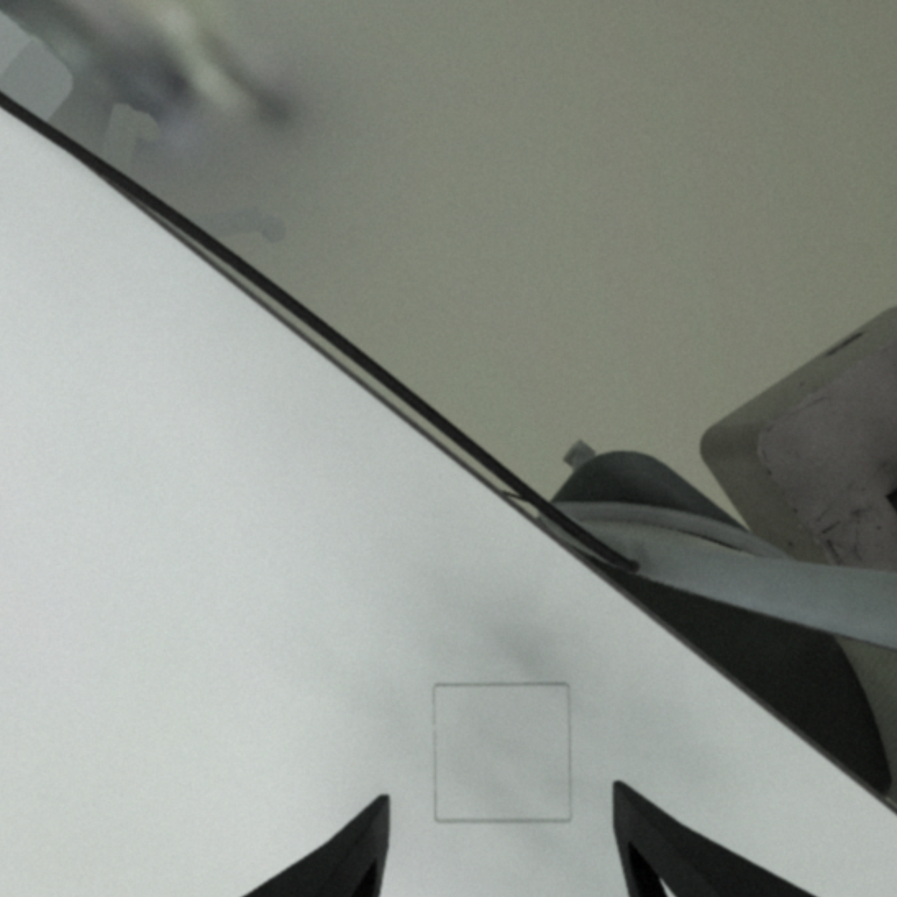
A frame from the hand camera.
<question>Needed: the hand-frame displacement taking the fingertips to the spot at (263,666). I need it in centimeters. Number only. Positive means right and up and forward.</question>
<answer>[-8.9, +2.6, +3.4]</answer>
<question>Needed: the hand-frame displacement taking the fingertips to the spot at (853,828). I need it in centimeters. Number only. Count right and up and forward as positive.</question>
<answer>[+13.1, -3.2, +3.2]</answer>
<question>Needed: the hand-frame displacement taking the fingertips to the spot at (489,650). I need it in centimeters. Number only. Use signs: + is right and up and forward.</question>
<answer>[-0.4, +3.3, +3.3]</answer>
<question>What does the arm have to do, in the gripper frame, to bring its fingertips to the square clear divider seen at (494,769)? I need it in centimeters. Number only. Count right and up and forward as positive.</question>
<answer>[-0.2, -1.0, +3.1]</answer>
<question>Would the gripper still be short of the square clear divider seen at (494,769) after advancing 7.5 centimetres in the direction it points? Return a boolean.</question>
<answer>False</answer>
